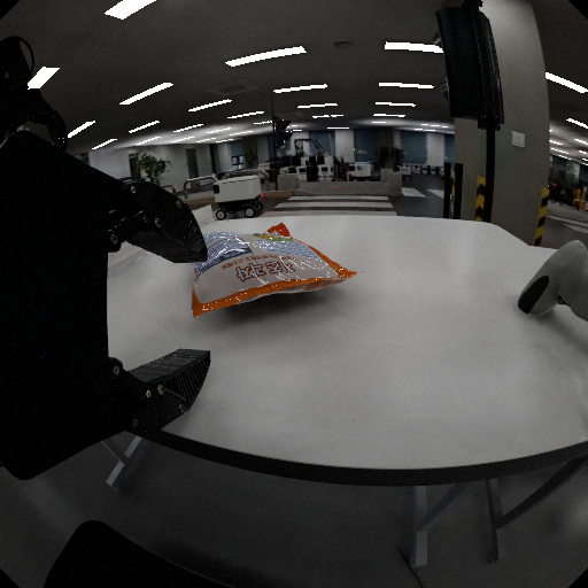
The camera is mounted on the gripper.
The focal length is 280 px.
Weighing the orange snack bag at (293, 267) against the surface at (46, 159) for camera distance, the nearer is the surface at (46, 159).
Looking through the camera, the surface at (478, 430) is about 0.127 m away.
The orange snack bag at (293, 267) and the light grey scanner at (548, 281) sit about 0.251 m from each other.
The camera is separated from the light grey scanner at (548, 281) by 0.184 m.
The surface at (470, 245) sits 0.412 m from the camera.
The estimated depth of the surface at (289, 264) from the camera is 0.251 m.
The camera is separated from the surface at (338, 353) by 0.209 m.
